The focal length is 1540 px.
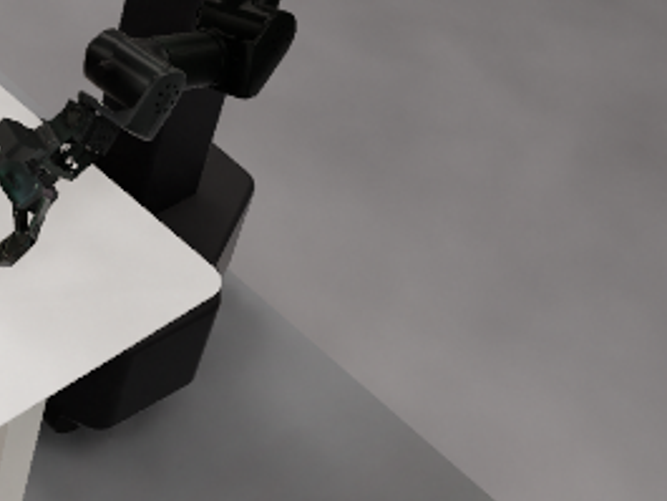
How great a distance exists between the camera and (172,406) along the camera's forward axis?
301.0 cm

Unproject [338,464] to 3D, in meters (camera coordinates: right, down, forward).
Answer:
(0.011, 0.420, 3.027)

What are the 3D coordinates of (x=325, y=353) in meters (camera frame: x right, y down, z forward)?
(-0.015, 0.215, 3.228)

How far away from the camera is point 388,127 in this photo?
381.8 centimetres

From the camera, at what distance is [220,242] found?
2.919 m

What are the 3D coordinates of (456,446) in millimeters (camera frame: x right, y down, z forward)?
(249, 398, 3149)

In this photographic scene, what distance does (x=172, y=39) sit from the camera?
6.763 feet

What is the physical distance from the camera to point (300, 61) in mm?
3906

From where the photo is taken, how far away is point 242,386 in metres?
3.099

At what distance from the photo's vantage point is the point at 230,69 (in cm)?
214.3

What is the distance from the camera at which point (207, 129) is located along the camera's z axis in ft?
9.398

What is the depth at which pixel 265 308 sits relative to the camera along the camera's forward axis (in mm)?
3271
